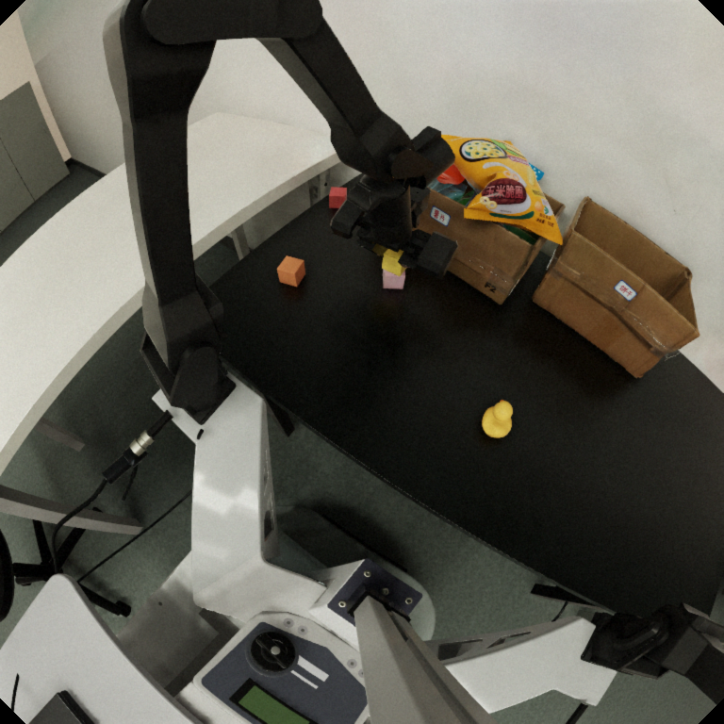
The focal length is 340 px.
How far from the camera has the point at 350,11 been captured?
1.454 feet

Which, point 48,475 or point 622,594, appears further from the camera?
point 48,475

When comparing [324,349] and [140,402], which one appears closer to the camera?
[324,349]

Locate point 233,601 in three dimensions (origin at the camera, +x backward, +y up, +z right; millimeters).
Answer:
(-311, -282, -151)

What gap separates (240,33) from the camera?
11.1 cm

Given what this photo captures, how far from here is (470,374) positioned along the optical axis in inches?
20.00

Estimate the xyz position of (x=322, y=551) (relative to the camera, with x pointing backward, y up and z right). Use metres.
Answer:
(-0.796, -0.496, -0.103)

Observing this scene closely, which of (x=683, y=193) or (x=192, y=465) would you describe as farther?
(x=192, y=465)

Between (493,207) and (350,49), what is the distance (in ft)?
1.709

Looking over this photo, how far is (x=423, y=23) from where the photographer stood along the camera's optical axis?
1.337ft

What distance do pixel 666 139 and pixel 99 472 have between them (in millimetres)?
1878

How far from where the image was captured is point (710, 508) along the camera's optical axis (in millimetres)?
380

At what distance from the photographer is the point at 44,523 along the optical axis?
2.850ft

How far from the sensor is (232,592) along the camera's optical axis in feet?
1.066

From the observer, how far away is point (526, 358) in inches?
20.72

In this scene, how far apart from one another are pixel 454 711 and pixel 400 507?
41.00 inches

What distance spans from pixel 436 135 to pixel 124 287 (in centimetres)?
54.5
